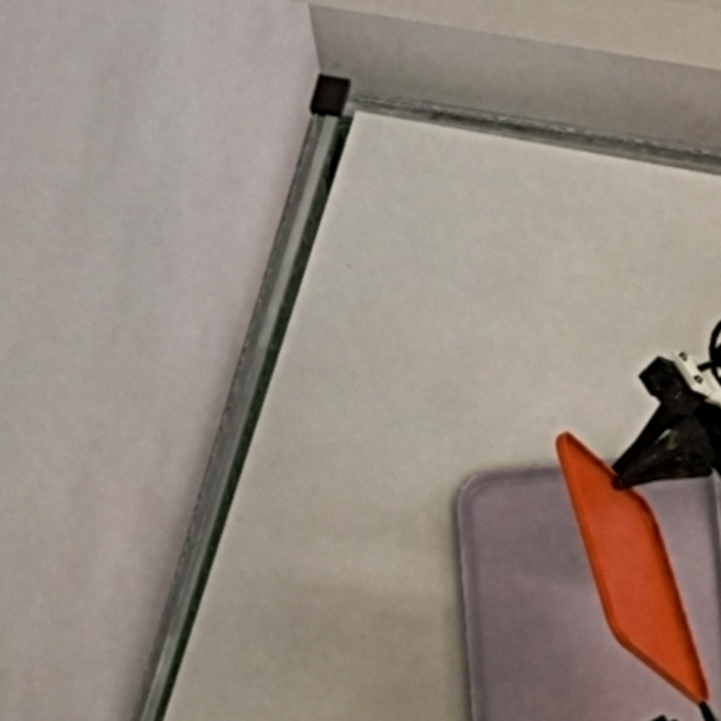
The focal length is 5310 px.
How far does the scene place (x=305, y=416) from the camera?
178.88 inches

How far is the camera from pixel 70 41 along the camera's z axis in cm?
390.5

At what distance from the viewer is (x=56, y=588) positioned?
413.1cm

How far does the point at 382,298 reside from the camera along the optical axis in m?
4.596

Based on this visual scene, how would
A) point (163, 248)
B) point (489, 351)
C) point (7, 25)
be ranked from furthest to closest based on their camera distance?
1. point (489, 351)
2. point (163, 248)
3. point (7, 25)

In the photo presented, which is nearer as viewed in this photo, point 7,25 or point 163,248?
point 7,25

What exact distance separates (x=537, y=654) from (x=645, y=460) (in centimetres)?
26.2

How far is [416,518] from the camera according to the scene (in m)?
4.483

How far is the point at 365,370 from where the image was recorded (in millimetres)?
4561

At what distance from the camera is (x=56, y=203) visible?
155.28 inches

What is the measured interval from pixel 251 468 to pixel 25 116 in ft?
2.496

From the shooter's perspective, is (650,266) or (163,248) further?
(650,266)

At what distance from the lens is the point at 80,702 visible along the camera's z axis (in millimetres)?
4261

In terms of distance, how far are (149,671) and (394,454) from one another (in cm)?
28.0

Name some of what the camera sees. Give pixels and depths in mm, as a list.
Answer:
- orange box lid (635,582): 4175 mm

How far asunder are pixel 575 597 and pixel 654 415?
263mm

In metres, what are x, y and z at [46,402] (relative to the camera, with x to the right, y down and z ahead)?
(-0.237, 0.032, 4.012)

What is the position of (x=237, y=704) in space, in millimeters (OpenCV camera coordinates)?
(-102, 286, 4409)
